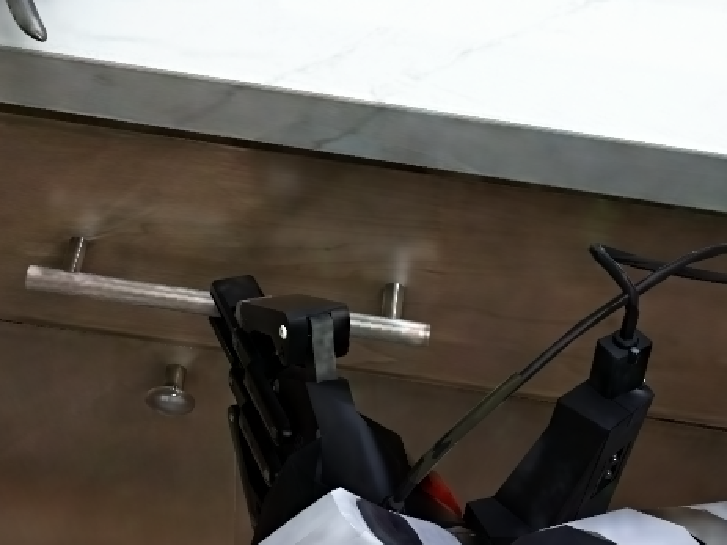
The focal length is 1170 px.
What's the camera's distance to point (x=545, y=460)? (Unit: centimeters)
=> 44.1 cm.
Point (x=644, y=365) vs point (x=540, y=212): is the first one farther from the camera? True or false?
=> False.
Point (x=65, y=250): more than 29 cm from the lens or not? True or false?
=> True.
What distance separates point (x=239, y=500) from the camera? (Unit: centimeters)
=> 88.7 cm.
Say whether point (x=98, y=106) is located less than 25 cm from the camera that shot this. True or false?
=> False.
